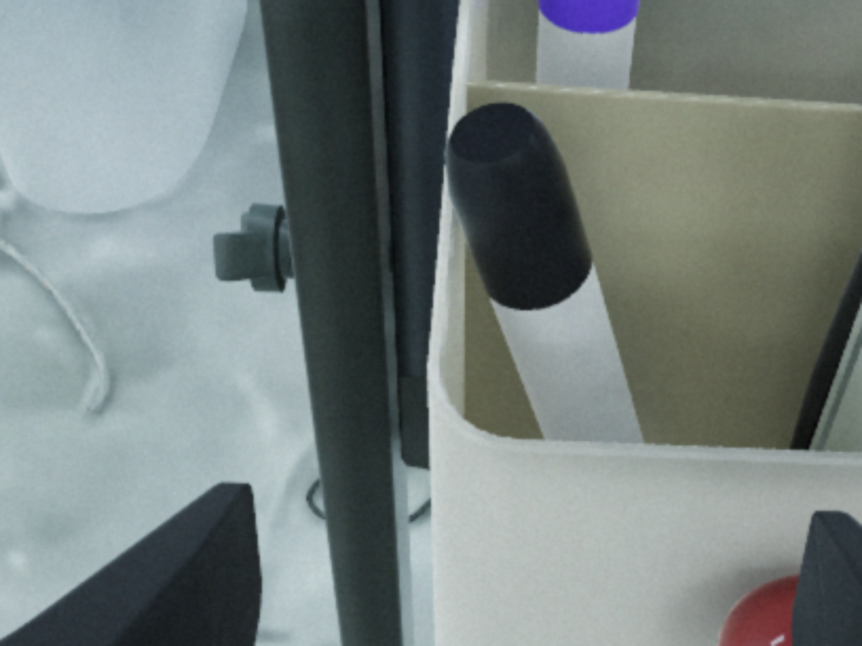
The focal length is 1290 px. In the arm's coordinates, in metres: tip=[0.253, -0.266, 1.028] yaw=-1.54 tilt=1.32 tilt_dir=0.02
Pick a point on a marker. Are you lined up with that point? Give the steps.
Marker: at (560, 366)
Where the gripper would land if it went straight down: below the picture
Error right in the picture: about 0.005 m
Error up in the picture: about 0.067 m
Picture right, in the arm's axes = (cos(yaw), sin(yaw)) = (cos(-1.54), sin(-1.54)) = (0.031, -1.000)
Picture up, in the arm's axes = (-sin(yaw), cos(yaw)) = (1.000, 0.031)
Move = error right * picture right + error up * picture up = 0.005 * (0.031, -1.000) + 0.067 * (1.000, 0.031) = (0.067, -0.003) m
New position = tip + move = (0.253, -0.266) + (0.067, -0.003) = (0.320, -0.269) m
Distance to move = sqrt(0.067^2 + (-0.003)^2) = 0.067 m
Lined up (within 0.02 m)? 0.067 >= 0.02, so no
